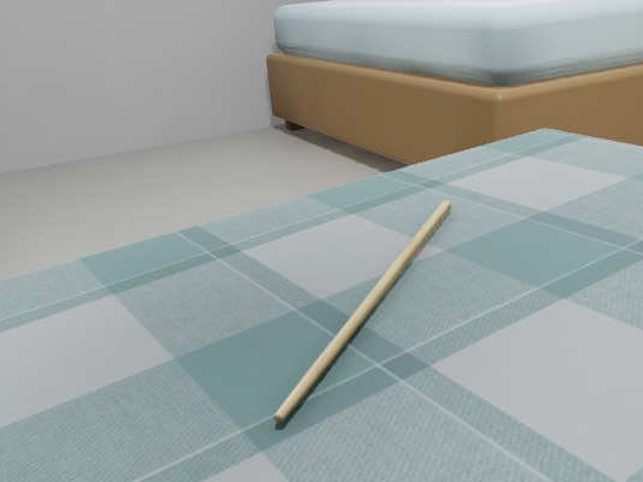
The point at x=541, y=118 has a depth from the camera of 1.6 meters.
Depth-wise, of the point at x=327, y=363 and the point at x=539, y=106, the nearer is the point at x=327, y=363.
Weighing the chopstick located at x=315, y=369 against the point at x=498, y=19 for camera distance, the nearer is the chopstick located at x=315, y=369.
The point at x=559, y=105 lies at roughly 1.6 meters from the camera.
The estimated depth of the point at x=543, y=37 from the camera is 1.6 meters.
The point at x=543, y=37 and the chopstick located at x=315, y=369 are 1.5 meters apart.
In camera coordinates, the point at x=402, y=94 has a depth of 1.9 meters.
